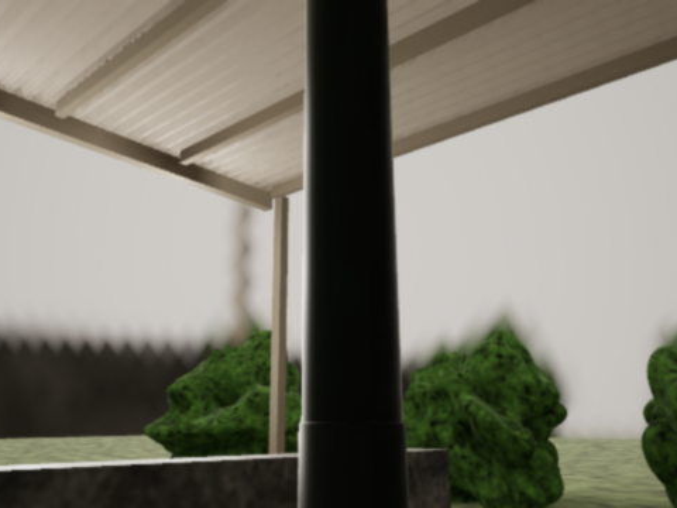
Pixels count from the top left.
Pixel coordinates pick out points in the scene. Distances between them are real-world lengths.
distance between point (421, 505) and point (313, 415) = 1391 millimetres.
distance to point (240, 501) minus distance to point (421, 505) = -318 millimetres.
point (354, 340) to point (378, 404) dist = 26 millimetres.
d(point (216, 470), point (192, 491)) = 61 millimetres.
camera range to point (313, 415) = 227 millimetres.
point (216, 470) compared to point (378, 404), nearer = Point (378, 404).
